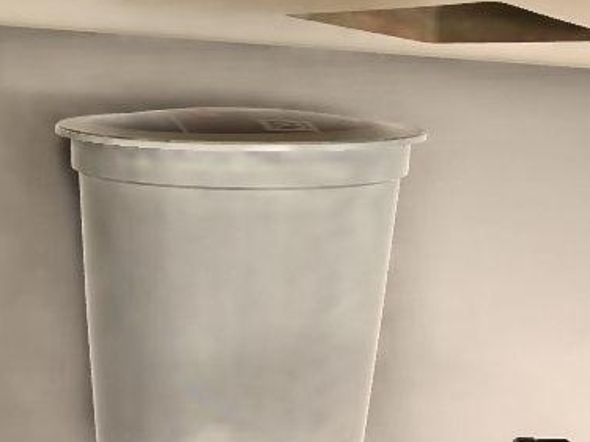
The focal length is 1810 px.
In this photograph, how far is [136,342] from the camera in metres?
0.23

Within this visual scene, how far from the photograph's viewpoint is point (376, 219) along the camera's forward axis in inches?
9.35

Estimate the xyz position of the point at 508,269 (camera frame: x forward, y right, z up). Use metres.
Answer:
(0.275, 0.032, -0.007)

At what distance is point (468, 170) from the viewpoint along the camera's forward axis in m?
0.28

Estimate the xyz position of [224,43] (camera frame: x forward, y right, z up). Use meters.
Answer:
(0.274, -0.011, 0.027)

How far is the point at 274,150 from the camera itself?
22.3 centimetres

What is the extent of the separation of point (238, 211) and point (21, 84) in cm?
6.0

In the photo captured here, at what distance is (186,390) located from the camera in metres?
0.23

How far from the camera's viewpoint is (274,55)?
27.4 cm

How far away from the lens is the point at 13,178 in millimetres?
271

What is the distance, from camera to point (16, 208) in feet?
0.89

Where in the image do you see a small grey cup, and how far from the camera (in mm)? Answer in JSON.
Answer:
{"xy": [274, 276], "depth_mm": 229}

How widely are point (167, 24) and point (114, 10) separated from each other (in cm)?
1.7
